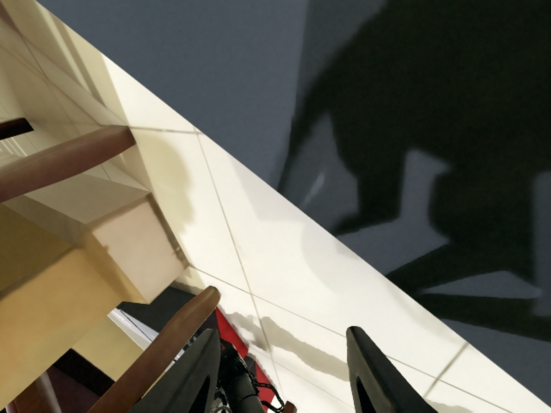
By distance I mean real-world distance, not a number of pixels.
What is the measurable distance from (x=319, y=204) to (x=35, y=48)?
1.558 feet

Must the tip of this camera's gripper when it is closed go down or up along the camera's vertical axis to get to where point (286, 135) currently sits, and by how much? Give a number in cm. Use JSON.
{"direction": "up", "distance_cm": 7.5}

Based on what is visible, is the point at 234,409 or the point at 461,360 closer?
the point at 461,360

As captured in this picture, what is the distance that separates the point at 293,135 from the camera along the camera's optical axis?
7.1cm

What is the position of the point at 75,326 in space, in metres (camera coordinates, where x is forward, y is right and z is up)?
(0.361, -0.314, -0.188)

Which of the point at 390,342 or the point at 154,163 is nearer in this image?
the point at 390,342

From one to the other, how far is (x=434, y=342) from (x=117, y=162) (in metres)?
0.523

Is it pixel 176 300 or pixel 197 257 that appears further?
pixel 176 300

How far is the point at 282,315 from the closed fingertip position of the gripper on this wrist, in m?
0.357

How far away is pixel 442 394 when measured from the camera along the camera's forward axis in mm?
312

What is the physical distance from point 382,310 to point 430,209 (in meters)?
0.258

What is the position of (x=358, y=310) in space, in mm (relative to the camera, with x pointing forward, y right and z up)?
(296, 107, -134)

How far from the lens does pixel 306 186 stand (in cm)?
7.9

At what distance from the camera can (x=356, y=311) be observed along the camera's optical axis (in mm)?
300

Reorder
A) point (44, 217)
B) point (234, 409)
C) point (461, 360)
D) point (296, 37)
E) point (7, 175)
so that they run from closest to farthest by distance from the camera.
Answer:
point (296, 37) → point (7, 175) → point (461, 360) → point (44, 217) → point (234, 409)

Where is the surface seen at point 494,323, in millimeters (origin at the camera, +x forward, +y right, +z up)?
(74, 70, -38)

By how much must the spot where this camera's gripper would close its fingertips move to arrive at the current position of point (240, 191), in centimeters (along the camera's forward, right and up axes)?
(18.5, -4.5, 7.1)

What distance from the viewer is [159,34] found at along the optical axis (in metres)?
0.074

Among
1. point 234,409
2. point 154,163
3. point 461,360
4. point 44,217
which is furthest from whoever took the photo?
point 234,409

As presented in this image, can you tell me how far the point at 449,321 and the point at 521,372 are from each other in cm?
2.8

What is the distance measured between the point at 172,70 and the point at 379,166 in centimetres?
7.5

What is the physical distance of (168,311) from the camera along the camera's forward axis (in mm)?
594

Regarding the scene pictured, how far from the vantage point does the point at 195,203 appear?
0.345 metres

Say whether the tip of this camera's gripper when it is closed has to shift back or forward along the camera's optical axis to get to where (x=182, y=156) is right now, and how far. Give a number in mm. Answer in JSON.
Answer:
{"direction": "forward", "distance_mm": 202}

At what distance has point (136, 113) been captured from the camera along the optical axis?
290mm

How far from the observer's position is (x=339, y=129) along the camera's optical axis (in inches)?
2.47

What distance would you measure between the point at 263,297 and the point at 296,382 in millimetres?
375
